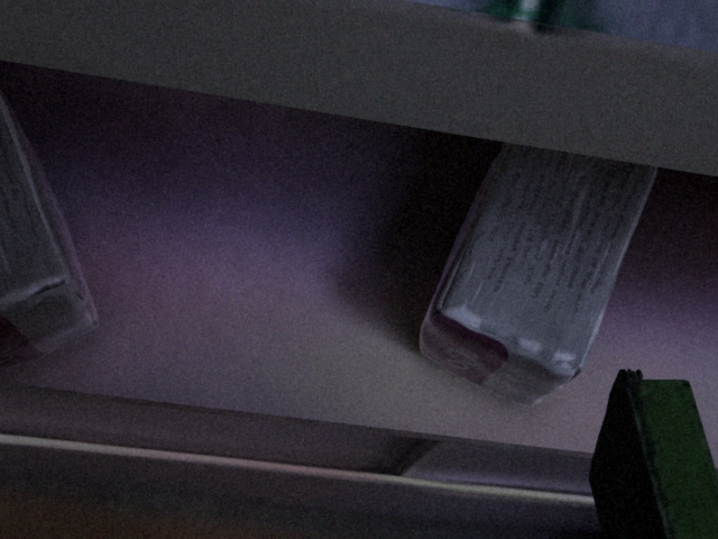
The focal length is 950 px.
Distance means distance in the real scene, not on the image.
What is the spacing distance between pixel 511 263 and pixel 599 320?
0.132 ft

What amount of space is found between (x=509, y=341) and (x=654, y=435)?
0.25 meters

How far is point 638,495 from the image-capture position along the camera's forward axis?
105 mm

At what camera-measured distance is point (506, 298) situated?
14.15 inches

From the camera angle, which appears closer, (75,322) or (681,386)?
(681,386)

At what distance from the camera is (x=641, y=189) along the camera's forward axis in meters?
0.38

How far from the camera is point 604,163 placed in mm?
381

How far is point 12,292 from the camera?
346mm

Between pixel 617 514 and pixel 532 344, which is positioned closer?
pixel 617 514

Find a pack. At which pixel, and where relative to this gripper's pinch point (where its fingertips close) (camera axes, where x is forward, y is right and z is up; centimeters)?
(552, 301), offset (23.0, 8.5, 0.0)

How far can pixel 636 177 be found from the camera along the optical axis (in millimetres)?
379

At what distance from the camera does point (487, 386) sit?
1.367ft

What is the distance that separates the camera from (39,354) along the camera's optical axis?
0.41 meters

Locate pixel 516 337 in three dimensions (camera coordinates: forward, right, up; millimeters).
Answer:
(356, 59, -25)

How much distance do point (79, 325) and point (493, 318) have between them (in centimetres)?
16.7

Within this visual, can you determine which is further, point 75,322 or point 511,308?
point 75,322

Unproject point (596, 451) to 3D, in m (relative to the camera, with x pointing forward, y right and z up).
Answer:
(0.124, 0.031, -0.024)
